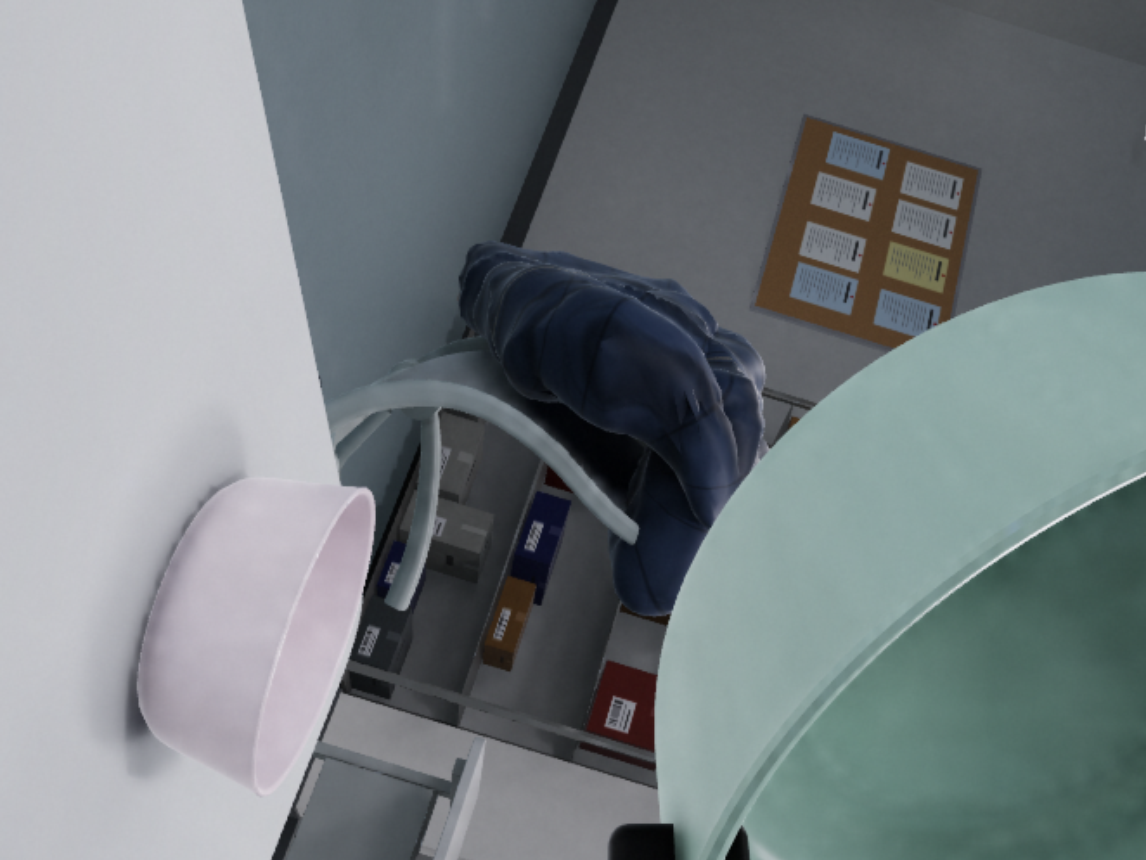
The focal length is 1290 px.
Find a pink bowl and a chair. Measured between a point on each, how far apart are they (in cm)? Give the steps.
Pink bowl: pixel (225, 630), depth ≈ 41.5 cm
Chair: pixel (566, 386), depth ≈ 120.5 cm
Offset across the image ≈ 16.7 cm
Depth offset = 120.5 - 41.5 = 79.0 cm
Straight-line distance = √(offset across the image² + depth offset²) = √(16.7² + 79.0²) = 80.7 cm
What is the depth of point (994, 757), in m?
0.178
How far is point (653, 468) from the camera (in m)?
1.256
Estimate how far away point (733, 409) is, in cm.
122.3
